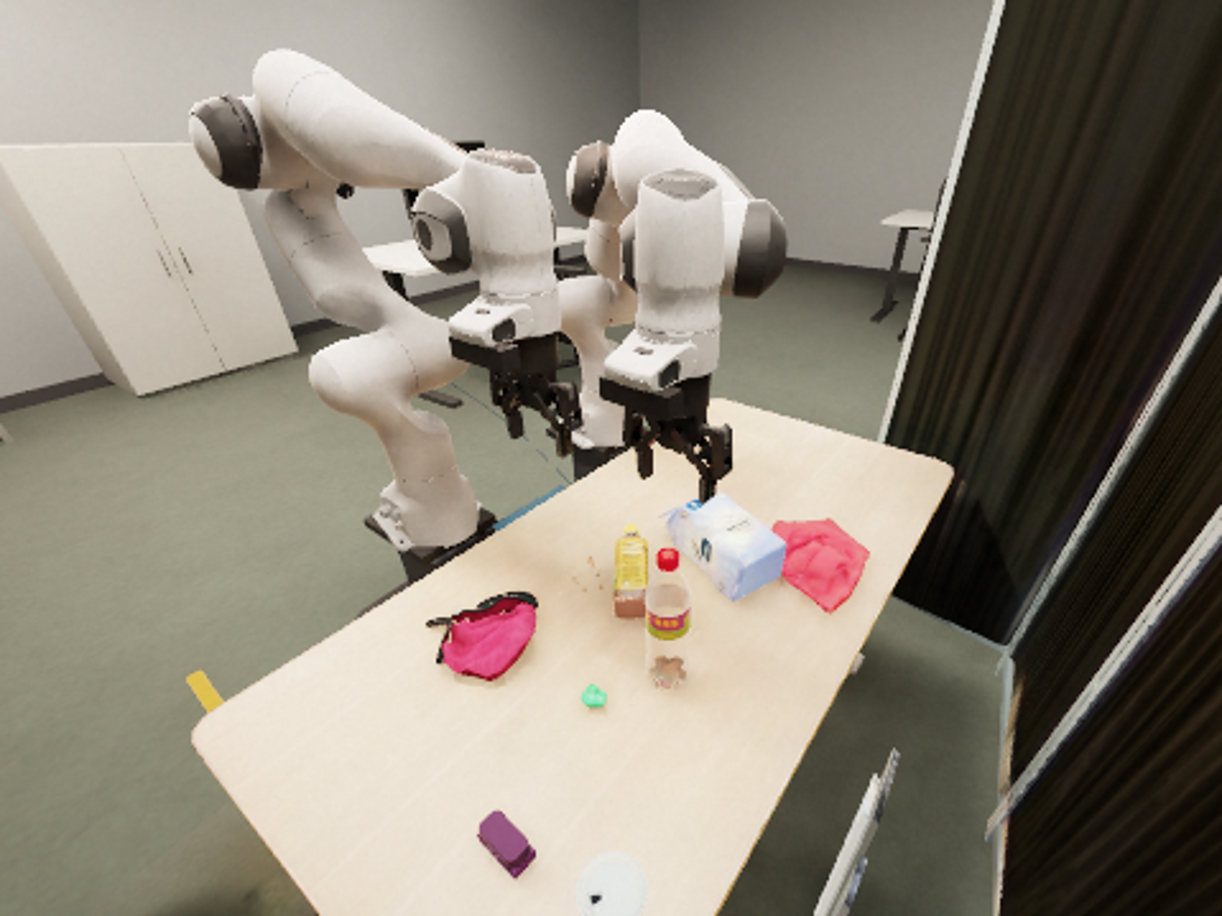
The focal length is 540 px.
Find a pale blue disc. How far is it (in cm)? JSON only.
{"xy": [621, 884], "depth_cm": 58.4}
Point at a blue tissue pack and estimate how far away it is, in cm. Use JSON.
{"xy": [715, 544], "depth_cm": 95.5}
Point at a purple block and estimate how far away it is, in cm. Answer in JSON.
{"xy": [521, 856], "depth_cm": 58.2}
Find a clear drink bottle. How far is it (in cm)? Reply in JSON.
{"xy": [672, 664], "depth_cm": 74.9}
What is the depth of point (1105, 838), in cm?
71.4
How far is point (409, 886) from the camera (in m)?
0.583
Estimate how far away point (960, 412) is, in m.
1.289
